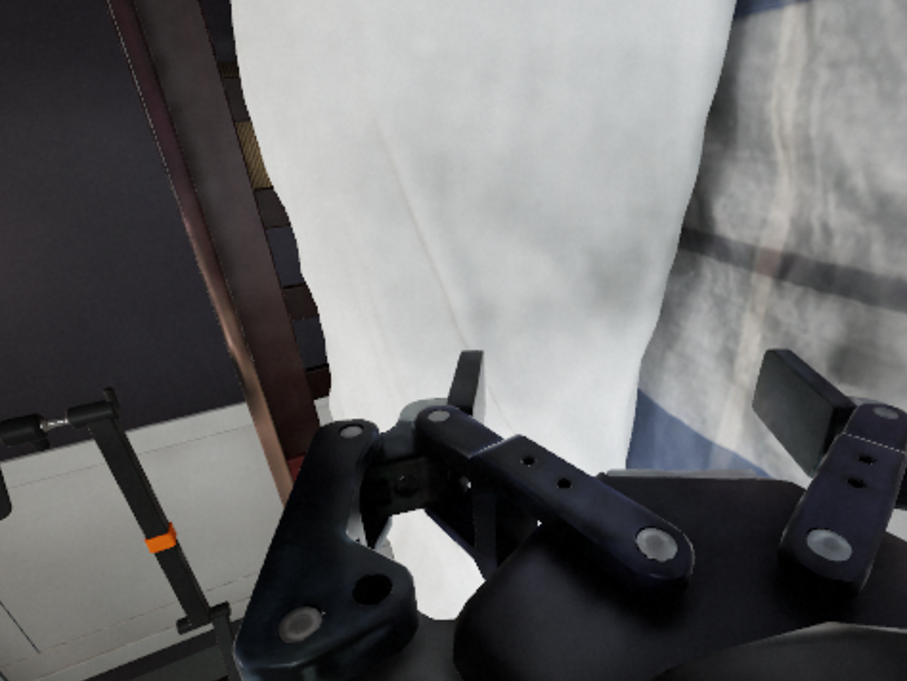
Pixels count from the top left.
Measured along the approach axis, the fingertips are short of the spot at pixel [768, 199] by 0.039 meters.
Aligning the fingers with the spot at pixel [768, 199], as seen in the wrist camera, takes a vertical move of 0.046 meters up.
From where the picture was taken, the spot at pixel [779, 272] is about 0.182 meters away.
